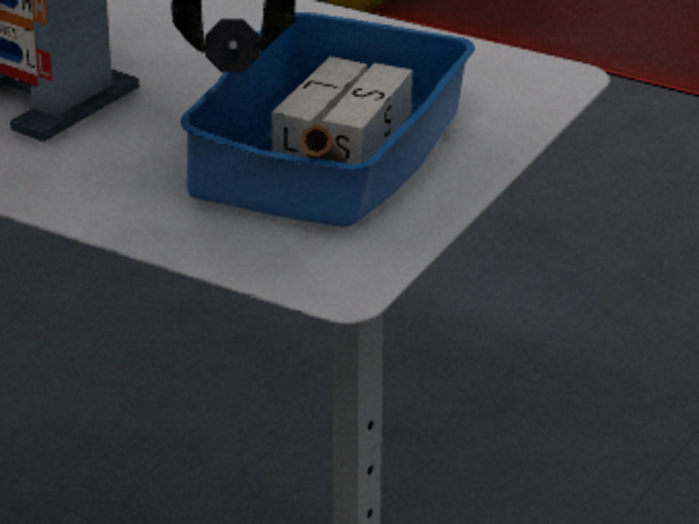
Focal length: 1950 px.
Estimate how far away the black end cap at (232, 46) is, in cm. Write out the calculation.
Actual size ~ 4.7 cm
Edge pixels: (232, 18), (232, 71)
Size in pixels = 71 - 18 = 53 px
Distance from the camera = focal length * actual size / size in pixels = 1950 * 4.7 / 53 = 172.9 cm
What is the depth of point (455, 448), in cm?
288.6
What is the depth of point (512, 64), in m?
2.227
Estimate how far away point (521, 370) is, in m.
3.059
